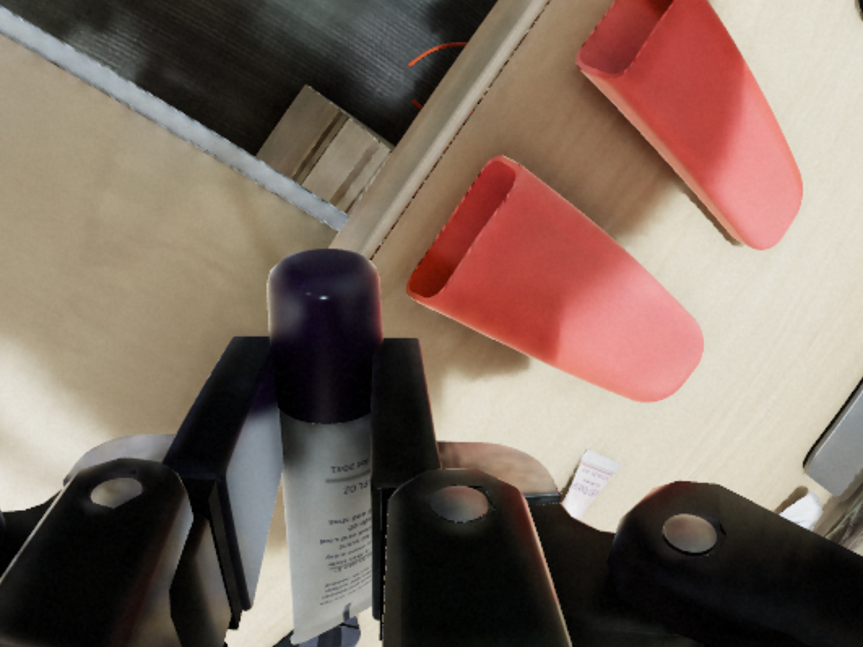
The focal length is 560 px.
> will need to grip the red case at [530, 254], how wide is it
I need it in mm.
~41 mm.
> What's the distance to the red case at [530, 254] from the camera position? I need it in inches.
~5.5 in.
